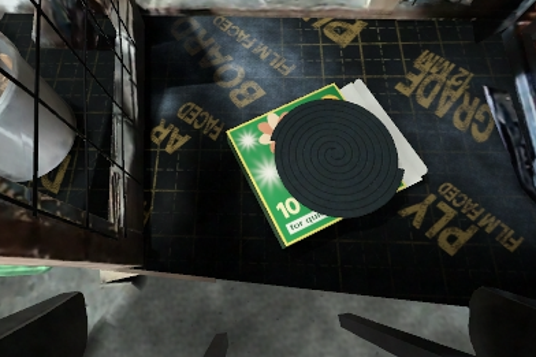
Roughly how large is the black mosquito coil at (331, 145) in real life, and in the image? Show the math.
True size ≈ 13.0 cm
Endpoints: (315, 99), (356, 217)
Size in pixels = √((356 − 315)² + (217 − 99)²) = 125 px
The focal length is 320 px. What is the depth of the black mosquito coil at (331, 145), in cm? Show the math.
Distance = focal length × true size / size in pixels = 320 × 13.0 / 125 = 33.3 cm
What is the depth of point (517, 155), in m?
0.339
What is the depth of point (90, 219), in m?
0.228
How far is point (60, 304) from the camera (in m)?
0.066
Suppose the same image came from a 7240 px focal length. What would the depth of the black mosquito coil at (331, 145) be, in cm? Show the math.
Distance = focal length × true size / size in pixels = 7240 × 13.0 / 125 = 753.0 cm
